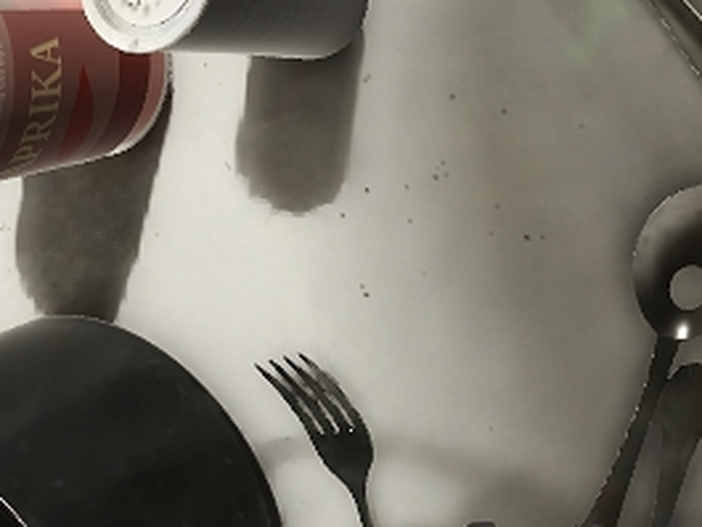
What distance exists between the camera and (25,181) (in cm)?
31.3

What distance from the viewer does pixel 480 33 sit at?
21.8 cm

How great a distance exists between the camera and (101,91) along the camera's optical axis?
23.2 cm

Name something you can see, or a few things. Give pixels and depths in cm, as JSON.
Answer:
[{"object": "metal utensil", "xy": [690, 422], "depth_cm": 21.6}, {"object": "jar", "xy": [30, 83], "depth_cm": 20.4}]

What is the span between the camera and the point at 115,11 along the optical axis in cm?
16.4

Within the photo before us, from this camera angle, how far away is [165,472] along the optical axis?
0.245 m

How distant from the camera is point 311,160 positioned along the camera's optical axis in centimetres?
25.1

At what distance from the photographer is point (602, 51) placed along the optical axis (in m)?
0.206

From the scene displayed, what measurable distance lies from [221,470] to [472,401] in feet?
0.326

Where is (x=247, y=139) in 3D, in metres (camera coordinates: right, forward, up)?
(-0.037, 0.259, 0.045)

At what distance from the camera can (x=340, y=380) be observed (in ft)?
0.884

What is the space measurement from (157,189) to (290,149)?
0.062m

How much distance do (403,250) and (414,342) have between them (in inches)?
1.31

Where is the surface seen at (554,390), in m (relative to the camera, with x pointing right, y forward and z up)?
(0.068, 0.236, -0.042)
